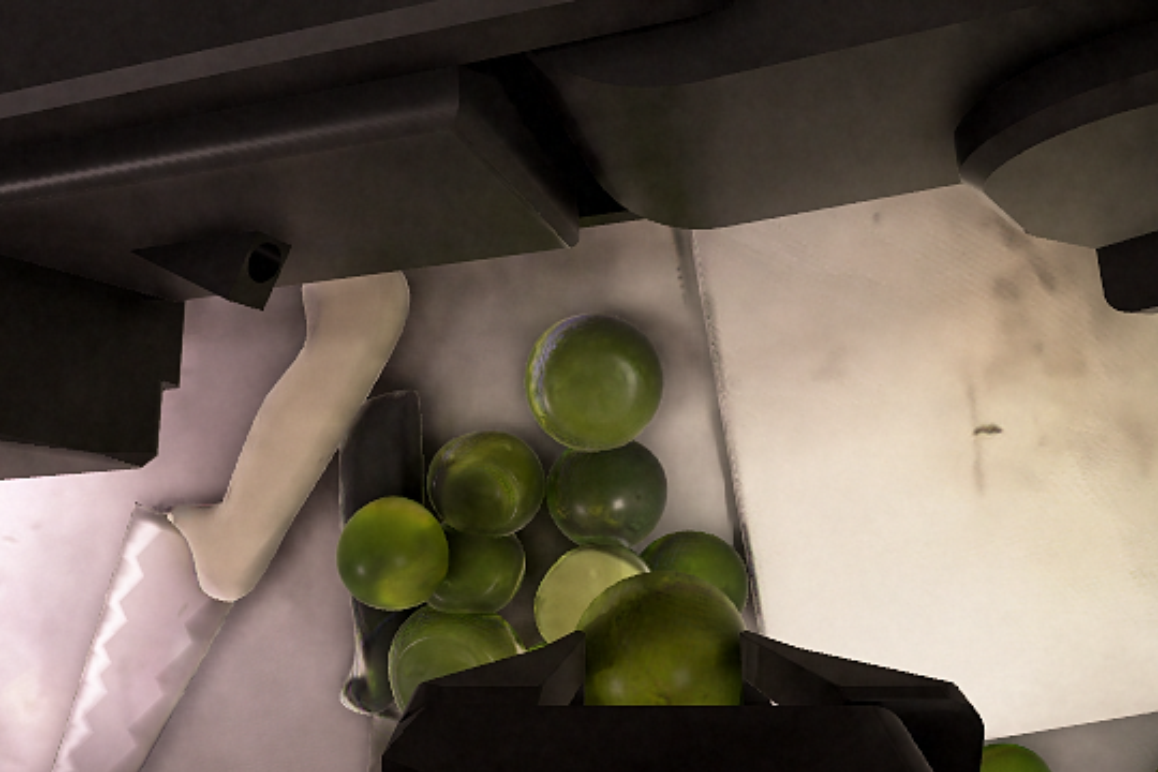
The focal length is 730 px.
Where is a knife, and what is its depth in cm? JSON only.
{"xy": [129, 706], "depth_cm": 29.3}
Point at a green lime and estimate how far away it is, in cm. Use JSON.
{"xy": [412, 554], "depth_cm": 24.5}
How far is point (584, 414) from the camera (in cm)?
24.8
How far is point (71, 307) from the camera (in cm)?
15.2
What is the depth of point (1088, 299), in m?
0.24
